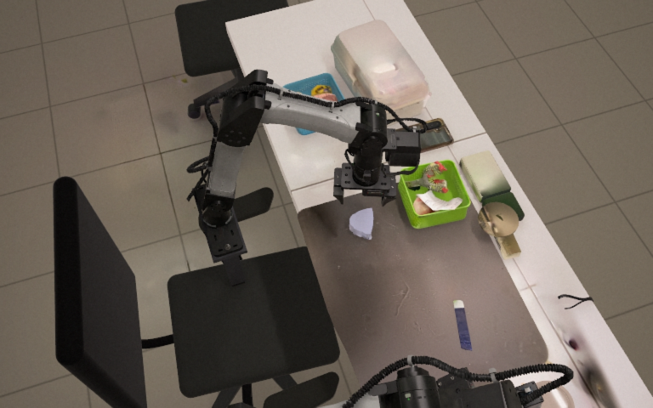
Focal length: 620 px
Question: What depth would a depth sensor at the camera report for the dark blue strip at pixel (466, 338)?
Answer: 1.32 m.

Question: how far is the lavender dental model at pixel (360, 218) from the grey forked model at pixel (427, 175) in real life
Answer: 0.19 m.

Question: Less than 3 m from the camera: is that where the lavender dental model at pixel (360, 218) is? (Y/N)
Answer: Y.

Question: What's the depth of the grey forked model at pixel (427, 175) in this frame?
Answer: 1.47 m.

